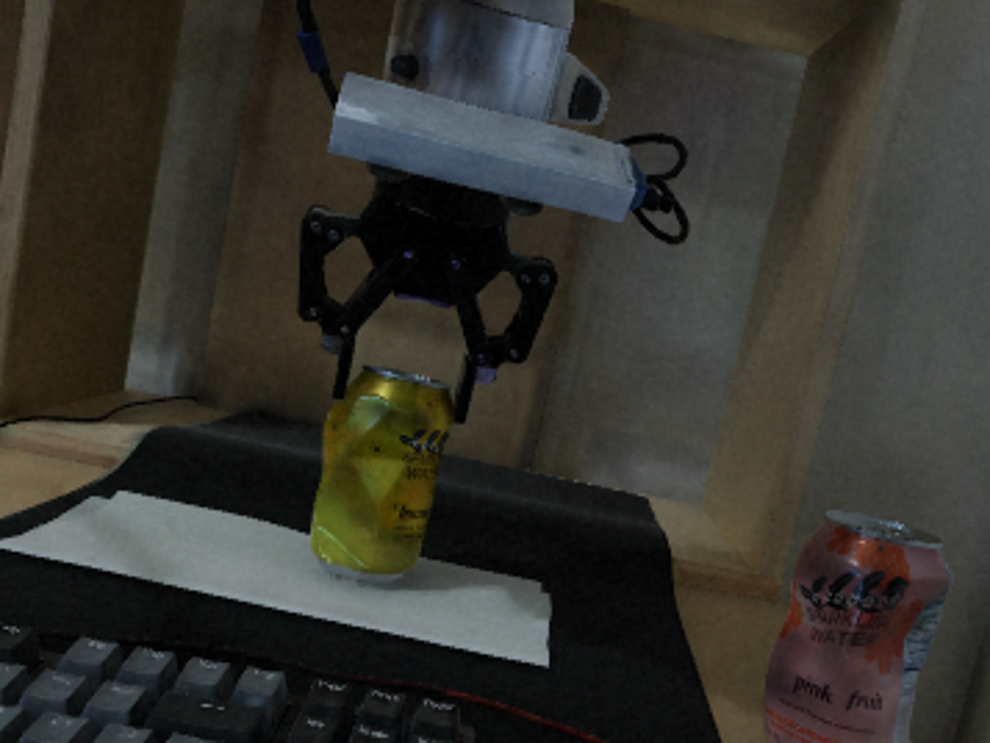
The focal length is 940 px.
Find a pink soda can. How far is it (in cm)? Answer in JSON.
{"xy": [902, 578], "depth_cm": 40.7}
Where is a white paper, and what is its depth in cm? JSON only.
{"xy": [262, 572], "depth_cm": 52.4}
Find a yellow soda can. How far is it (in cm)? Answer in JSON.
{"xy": [403, 456], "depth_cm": 52.7}
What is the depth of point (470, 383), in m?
0.544
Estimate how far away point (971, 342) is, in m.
1.000
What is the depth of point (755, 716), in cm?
49.4
